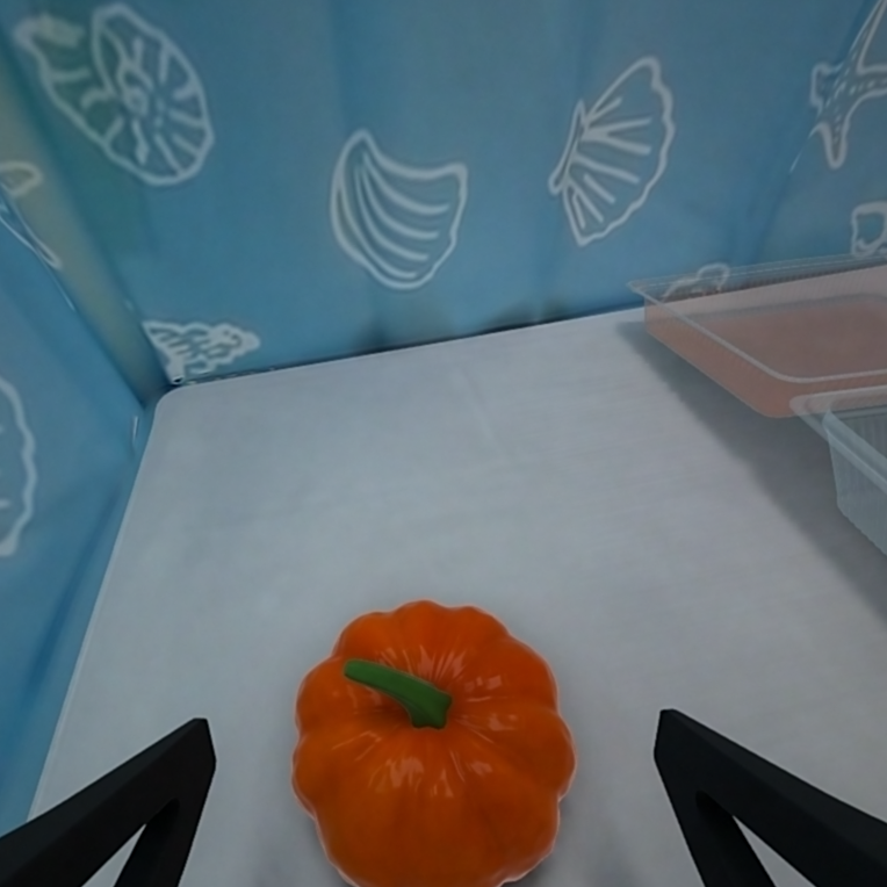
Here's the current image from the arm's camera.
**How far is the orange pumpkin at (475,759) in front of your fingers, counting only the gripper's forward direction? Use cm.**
1.3 cm

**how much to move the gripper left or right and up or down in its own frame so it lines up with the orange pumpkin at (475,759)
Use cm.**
Right: 1.2 cm, then down: 2.1 cm

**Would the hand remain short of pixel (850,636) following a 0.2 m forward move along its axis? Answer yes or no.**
No

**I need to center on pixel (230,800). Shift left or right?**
Left

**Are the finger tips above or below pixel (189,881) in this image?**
Above

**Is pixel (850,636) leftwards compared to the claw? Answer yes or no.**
No

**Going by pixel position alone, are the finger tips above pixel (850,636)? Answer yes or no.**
No

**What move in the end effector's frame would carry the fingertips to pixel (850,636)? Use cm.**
Right: 17.8 cm, then down: 3.1 cm, then forward: 8.4 cm

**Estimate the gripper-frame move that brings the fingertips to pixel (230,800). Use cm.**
Left: 7.2 cm, then down: 7.6 cm, then forward: 4.3 cm

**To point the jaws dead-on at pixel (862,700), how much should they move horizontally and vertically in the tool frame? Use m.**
Right: 0.166 m, then down: 0.044 m

